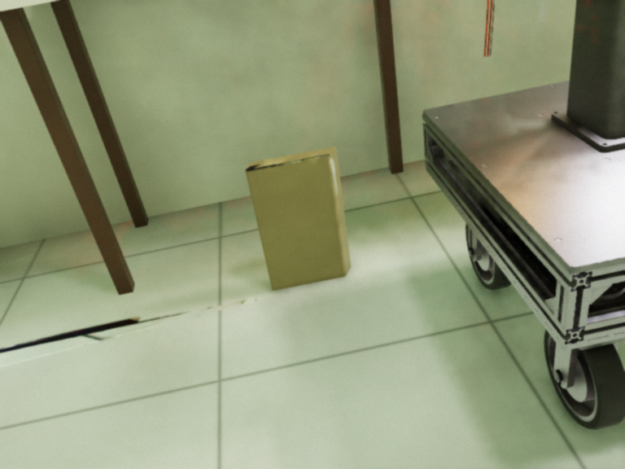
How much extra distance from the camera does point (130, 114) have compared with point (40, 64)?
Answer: 0.51 m
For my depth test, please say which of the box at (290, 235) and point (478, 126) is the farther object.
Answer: the box at (290, 235)
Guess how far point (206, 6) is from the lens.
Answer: 1.60 m
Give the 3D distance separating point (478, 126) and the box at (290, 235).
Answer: 0.51 m
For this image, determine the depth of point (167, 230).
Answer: 1.80 m
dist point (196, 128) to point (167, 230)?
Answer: 0.34 m
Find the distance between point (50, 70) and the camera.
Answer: 1.62 m
